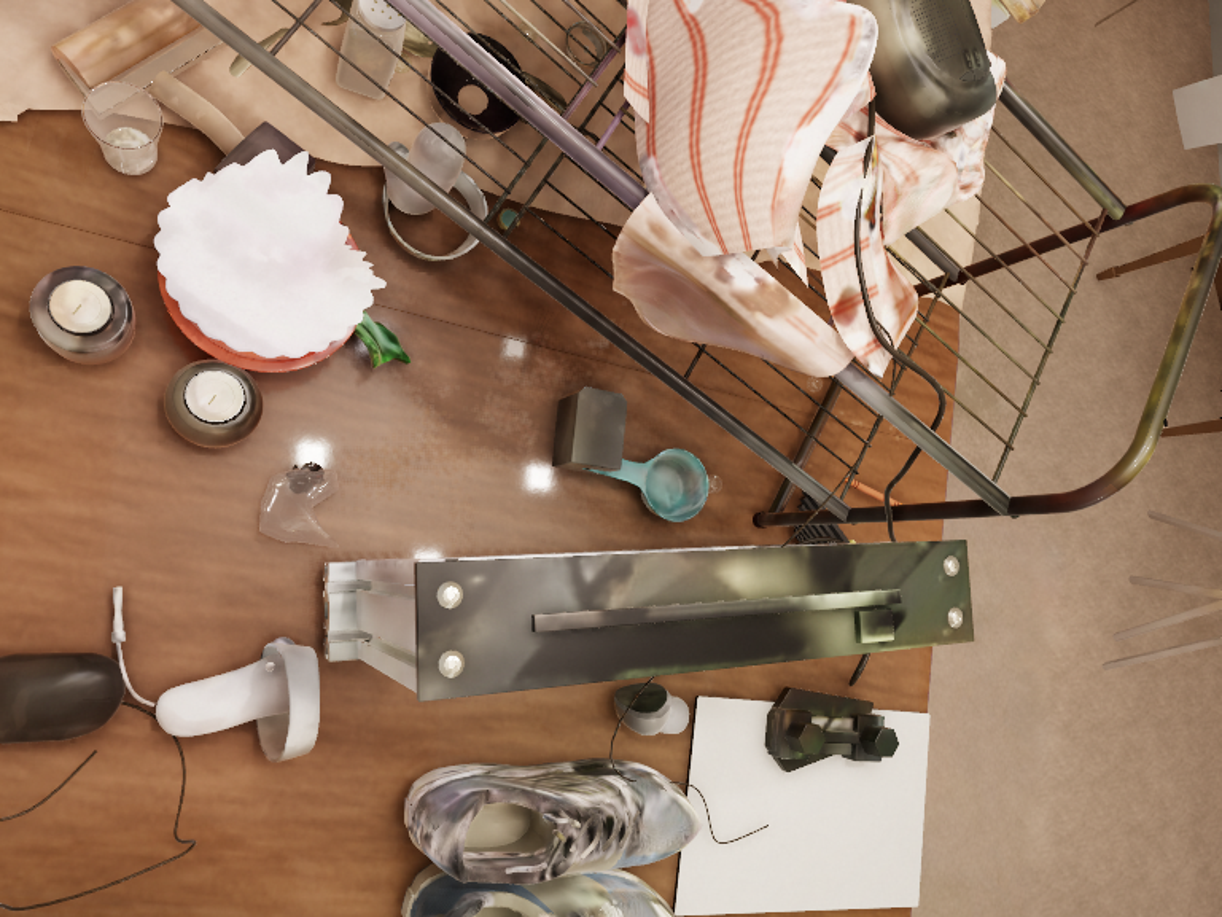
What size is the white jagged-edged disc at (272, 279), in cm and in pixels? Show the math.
Physical size ≈ 14.9 cm
Opposite edges: (216, 172), (310, 351)
Apparent size = √((310 - 216)² + (351 - 172)²) = 202 px
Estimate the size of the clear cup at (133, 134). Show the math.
Physical size ≈ 7.2 cm
Opposite edges: (103, 83), (152, 167)
Apparent size = √((152 - 103)² + (167 - 83)²) = 97 px
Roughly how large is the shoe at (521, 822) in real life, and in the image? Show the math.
Physical size ≈ 25.5 cm
Opposite edges: (407, 828), (698, 815)
Apparent size = √((698 - 407)² + (828 - 815)²) = 291 px
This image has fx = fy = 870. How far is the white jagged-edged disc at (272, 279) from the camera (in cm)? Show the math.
Distance = focal length · physical size / apparent size = 870 · 14.9 / 202 = 64.2 cm
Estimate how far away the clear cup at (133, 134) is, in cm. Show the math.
Distance = focal length · physical size / apparent size = 870 · 7.2 / 97 = 64.6 cm
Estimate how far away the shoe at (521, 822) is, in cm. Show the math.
Distance = focal length · physical size / apparent size = 870 · 25.5 / 291 = 76.2 cm
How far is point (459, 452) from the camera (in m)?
0.79
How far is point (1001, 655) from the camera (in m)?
2.08
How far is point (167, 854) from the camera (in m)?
0.66
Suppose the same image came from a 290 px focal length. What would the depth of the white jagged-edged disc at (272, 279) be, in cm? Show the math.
Distance = focal length · physical size / apparent size = 290 · 14.9 / 202 = 21.4 cm
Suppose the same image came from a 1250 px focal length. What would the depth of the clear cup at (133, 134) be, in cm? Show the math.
Distance = focal length · physical size / apparent size = 1250 · 7.2 / 97 = 92.8 cm
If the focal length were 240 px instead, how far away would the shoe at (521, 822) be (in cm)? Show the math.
Distance = focal length · physical size / apparent size = 240 · 25.5 / 291 = 21.0 cm
